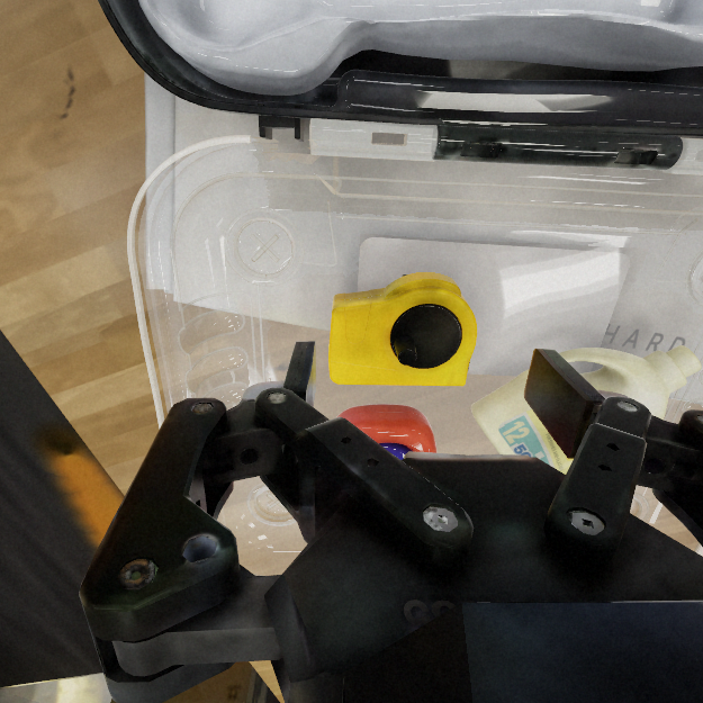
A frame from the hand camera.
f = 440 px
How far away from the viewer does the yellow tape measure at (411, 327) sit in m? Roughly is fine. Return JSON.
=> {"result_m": 0.18}
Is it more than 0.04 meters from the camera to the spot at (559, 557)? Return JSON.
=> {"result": true}
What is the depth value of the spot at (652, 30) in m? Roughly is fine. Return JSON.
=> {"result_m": 0.13}
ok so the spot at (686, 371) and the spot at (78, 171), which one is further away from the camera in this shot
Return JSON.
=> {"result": "spot at (78, 171)"}
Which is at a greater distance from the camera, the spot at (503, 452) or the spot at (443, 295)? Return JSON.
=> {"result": "spot at (503, 452)"}
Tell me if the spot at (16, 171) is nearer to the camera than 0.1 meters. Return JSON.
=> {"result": false}
